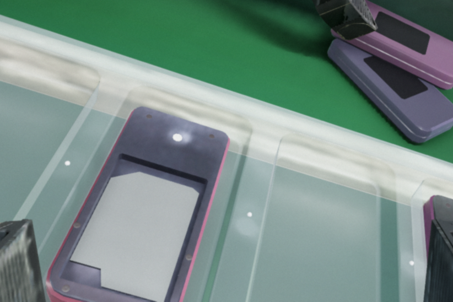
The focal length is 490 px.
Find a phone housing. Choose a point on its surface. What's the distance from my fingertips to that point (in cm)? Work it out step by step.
Where the fingertips would meet: at (264, 245), depth: about 10.5 cm
Phone housing: at (418, 122), depth: about 35.7 cm
Ahead = object depth - fingertip depth = 35.7 - 10.5 = 25.2 cm
Right of the fingertips: about 10.7 cm
Down from the fingertips: about -3.7 cm
Distance = sqrt(ahead^2 + right^2 + down^2) = sqrt(25.2^2 + 10.7^2 + (-3.7)^2) = 27.6 cm
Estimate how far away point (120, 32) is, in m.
0.354
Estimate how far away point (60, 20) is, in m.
0.343
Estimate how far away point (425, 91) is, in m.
0.385
